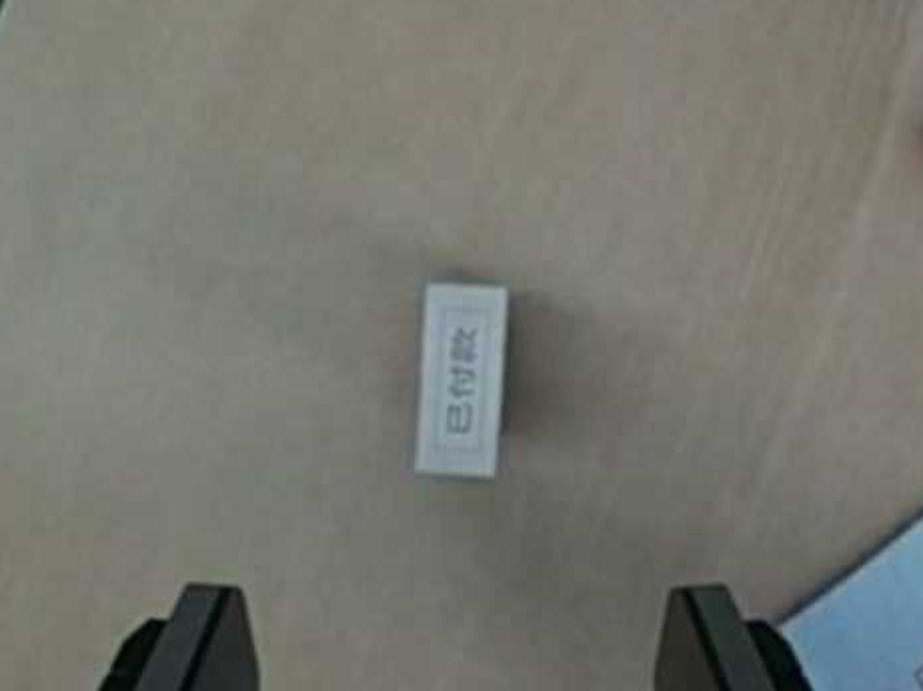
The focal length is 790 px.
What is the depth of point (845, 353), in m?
0.203
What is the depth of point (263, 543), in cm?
20.8
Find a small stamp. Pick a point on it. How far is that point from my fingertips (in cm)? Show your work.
Where the fingertips would meet: at (456, 654), depth ≈ 9.9 cm
Small stamp: at (449, 427), depth ≈ 13.9 cm
Ahead = object depth - fingertip depth = 13.9 - 9.9 = 4.0 cm
Right of the fingertips ≈ -0.1 cm
Down from the fingertips ≈ -2.6 cm
Straight-line distance = sqrt(ahead^2 + right^2 + down^2) = sqrt(4.0^2 + (-0.1)^2 + (-2.6)^2) = 4.8 cm
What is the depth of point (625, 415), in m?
0.205
